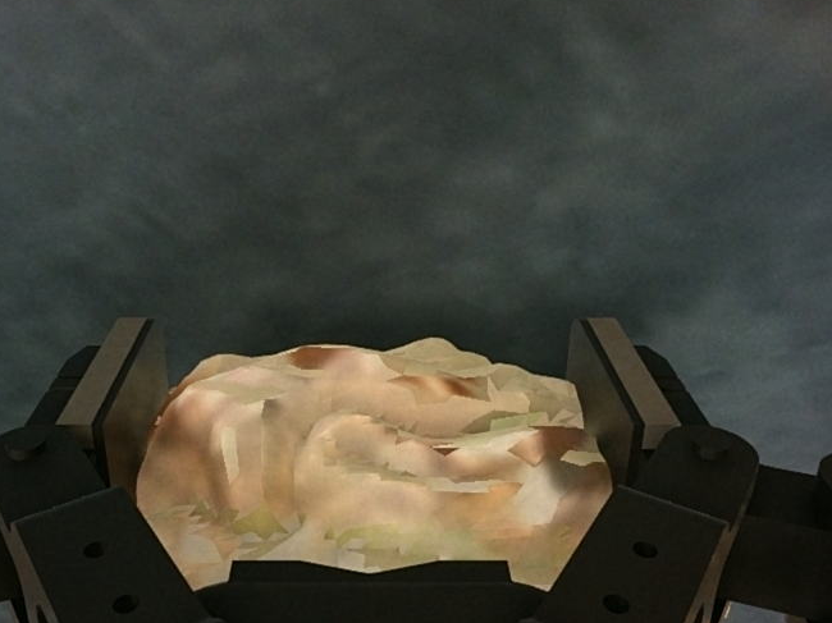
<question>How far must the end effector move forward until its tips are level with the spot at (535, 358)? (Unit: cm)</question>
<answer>2.8 centimetres</answer>
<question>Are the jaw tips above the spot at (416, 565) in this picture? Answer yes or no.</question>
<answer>Yes</answer>
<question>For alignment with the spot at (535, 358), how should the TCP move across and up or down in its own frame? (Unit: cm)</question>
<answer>Right by 3.8 centimetres, down by 1.6 centimetres</answer>
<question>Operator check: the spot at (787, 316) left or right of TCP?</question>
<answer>Right</answer>
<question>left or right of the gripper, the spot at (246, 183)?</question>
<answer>Left</answer>
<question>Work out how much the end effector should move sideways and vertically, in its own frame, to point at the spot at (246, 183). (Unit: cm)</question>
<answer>Left by 2.2 centimetres, up by 3.0 centimetres</answer>
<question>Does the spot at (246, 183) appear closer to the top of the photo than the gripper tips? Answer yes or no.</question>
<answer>Yes</answer>
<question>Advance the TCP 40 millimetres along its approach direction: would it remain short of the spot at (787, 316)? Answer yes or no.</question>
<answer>No</answer>
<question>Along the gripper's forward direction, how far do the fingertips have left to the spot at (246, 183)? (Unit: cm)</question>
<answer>1.3 centimetres</answer>
